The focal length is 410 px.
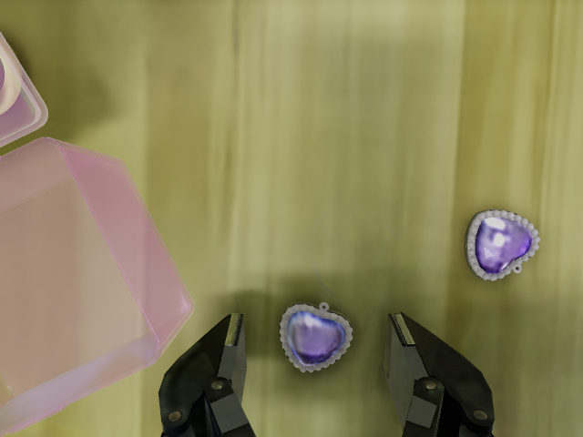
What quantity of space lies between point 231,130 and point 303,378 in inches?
4.65

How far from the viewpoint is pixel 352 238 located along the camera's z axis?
18.6cm

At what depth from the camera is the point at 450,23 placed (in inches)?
7.15

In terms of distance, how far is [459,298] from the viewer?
0.615 ft

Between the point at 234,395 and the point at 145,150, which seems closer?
the point at 234,395

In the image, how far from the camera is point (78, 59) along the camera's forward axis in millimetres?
181

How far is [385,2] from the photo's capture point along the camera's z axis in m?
0.181

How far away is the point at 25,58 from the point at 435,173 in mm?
191

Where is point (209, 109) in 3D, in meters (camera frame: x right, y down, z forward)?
(-0.037, -0.049, 0.183)

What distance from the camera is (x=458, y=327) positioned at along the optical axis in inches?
7.41

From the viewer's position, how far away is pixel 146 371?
0.188 m

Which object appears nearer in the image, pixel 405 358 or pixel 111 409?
pixel 405 358

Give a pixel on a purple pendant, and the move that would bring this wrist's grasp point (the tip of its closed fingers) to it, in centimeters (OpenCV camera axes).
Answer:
(309, 338), offset (-0.2, 0.3, 0.8)

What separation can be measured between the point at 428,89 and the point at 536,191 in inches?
2.66

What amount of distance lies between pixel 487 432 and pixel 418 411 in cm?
1.9

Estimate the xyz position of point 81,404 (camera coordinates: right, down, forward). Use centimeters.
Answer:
(-9.7, 8.6, 18.9)

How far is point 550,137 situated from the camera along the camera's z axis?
18.4 centimetres
